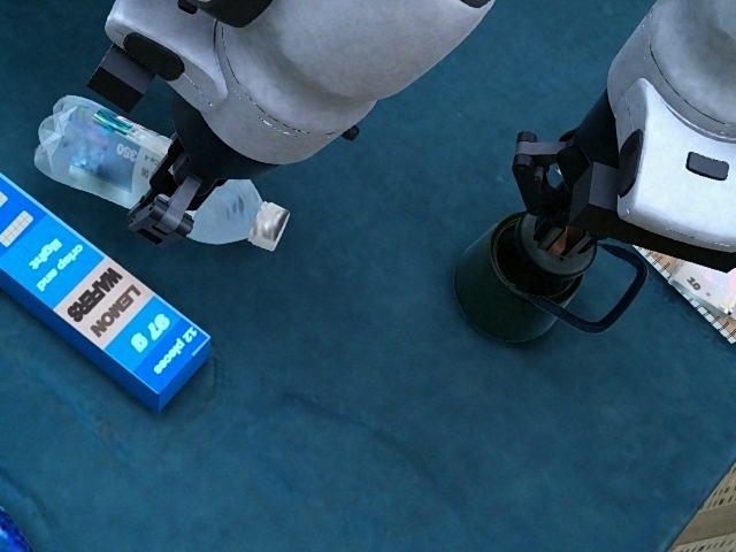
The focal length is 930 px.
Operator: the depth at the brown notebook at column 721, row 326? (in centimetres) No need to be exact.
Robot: 77 centimetres
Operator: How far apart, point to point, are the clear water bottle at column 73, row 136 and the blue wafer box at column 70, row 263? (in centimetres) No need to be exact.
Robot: 9 centimetres
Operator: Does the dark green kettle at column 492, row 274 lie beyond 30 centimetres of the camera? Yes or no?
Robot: yes
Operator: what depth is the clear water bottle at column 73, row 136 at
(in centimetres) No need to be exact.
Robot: 61 centimetres
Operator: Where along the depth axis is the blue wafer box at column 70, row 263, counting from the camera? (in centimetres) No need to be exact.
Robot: 63 centimetres
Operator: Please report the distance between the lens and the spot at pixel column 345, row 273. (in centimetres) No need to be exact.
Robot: 72 centimetres
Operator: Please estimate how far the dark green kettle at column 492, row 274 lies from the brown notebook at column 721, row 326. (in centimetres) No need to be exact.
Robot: 23 centimetres
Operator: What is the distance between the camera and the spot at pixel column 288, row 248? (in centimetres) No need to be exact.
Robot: 72 centimetres
